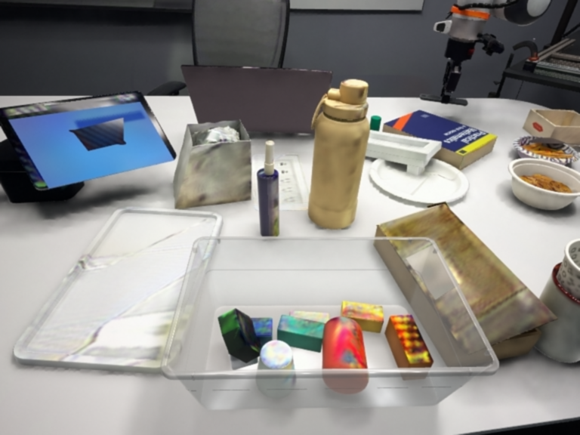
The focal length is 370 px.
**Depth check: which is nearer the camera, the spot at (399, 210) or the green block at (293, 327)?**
green block at (293, 327)

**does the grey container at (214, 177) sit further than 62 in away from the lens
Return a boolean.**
false

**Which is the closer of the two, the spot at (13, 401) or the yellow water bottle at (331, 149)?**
spot at (13, 401)

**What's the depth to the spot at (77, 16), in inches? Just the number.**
77.7

